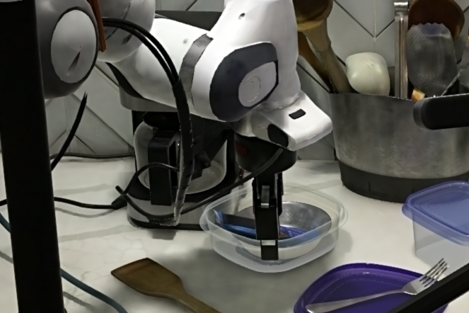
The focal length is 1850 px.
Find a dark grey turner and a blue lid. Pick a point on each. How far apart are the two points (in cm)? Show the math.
Dark grey turner: at (421, 44), depth ≈ 248.5 cm
Blue lid: at (467, 208), depth ≈ 232.0 cm
Difference in the image plane ≈ 22.4 cm
Depth difference = 248.5 - 232.0 = 16.5 cm
Distance = sqrt(difference in the image plane^2 + depth difference^2) = sqrt(22.4^2 + 16.5^2) = 27.8 cm
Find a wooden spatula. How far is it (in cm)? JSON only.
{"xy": [166, 285], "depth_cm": 230.0}
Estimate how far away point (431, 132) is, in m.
2.435
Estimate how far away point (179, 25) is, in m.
2.109
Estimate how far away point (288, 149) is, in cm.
220.0
